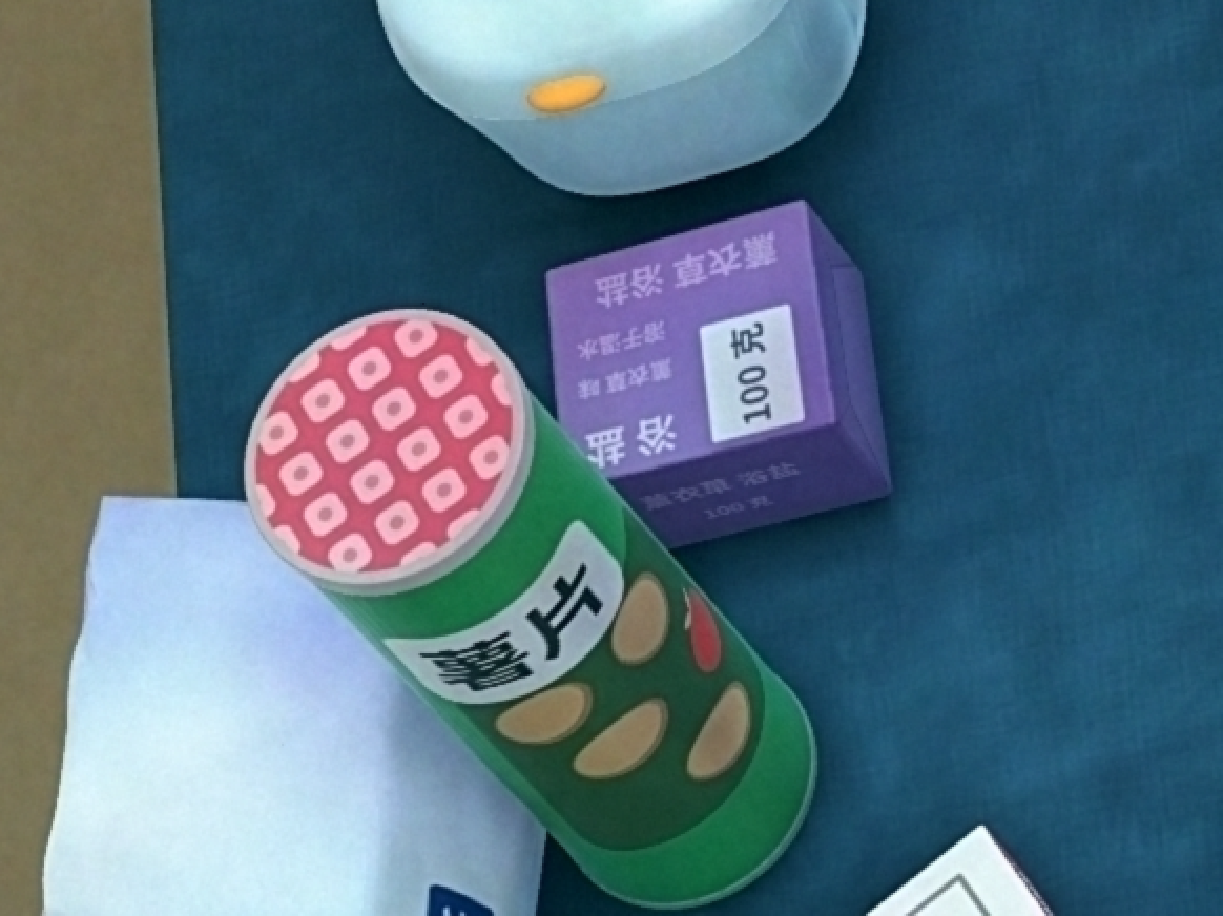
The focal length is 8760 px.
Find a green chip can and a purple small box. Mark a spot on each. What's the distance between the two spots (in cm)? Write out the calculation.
Green chip can: at (520, 635), depth ≈ 204.3 cm
Purple small box: at (765, 320), depth ≈ 218.9 cm
Offset across the image ≈ 9.4 cm
Depth offset = 218.9 - 204.3 = 14.6 cm
Distance = √(offset across the image² + depth offset²) = √(9.4² + 14.6²) = 17.4 cm
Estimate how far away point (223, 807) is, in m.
2.12
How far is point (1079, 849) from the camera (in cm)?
213.9
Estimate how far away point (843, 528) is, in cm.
220.6
